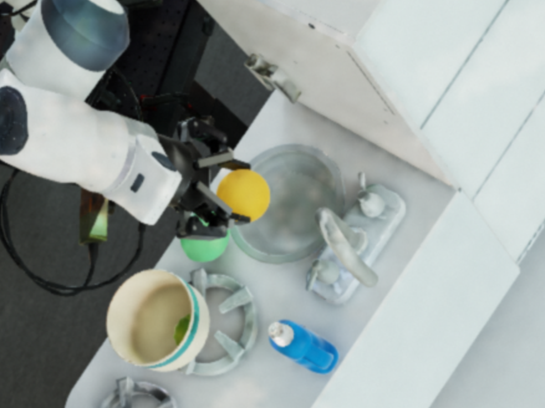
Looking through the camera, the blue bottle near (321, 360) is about 4.0 feet away.
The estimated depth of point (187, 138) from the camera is 4.1 feet.
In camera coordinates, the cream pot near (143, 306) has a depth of 4.6 feet.
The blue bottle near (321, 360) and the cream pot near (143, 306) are 0.9 feet apart.
